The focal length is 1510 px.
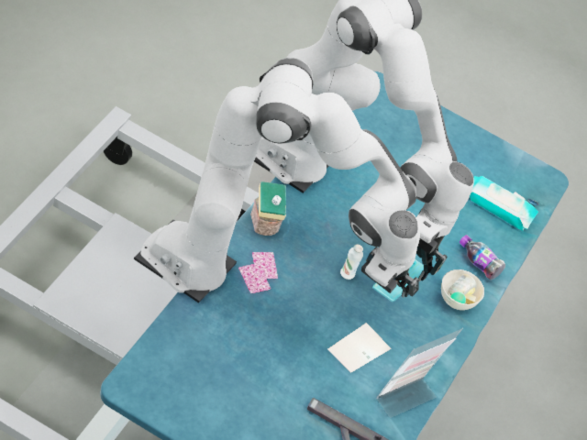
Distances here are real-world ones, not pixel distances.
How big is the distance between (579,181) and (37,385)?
2.160 metres

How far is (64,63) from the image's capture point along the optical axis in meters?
5.214

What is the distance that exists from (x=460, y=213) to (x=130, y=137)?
1208mm

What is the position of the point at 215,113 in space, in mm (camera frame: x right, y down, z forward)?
(-268, -370, 5230)

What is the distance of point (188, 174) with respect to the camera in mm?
4815

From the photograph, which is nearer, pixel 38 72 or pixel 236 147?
pixel 236 147

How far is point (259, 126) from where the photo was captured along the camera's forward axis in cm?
328.7

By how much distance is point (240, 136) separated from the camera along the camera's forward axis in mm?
3383

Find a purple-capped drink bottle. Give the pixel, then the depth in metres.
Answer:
(474,254), 4.029 metres

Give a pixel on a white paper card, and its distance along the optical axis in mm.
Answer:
[368, 343], 3807 mm

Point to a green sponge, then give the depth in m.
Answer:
(266, 204), 3.888 m

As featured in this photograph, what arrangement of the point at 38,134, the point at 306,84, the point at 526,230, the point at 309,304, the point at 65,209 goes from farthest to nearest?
the point at 38,134 > the point at 65,209 > the point at 526,230 > the point at 309,304 > the point at 306,84

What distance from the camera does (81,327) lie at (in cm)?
429.9

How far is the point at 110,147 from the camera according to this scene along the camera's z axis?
491.4 centimetres

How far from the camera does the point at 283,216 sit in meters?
3.892

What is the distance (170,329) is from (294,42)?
6.892ft

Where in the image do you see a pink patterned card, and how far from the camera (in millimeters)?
(265, 257), 3910 millimeters

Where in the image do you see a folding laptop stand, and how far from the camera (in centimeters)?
[364, 434], 361.0 centimeters

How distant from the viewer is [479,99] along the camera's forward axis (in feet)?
18.348

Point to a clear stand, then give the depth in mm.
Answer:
[422,357], 3599 mm

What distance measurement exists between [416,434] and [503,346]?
1253 millimetres

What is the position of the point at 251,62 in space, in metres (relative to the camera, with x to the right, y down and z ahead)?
(-0.150, -0.566, 5.435)

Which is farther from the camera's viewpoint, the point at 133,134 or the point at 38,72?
the point at 38,72
